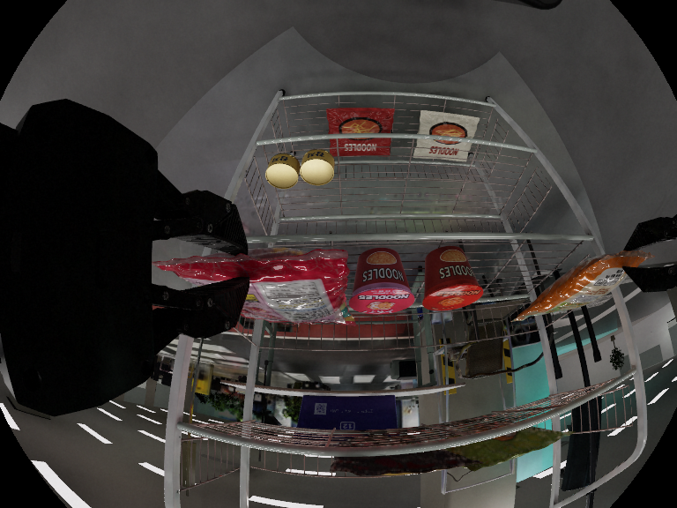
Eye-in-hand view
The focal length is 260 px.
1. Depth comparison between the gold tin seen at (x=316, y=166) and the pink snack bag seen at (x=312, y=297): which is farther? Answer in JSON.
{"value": "gold tin"}
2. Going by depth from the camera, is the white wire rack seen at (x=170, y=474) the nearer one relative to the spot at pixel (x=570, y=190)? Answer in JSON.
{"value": true}
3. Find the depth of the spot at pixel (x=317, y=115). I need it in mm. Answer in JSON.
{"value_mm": 763}
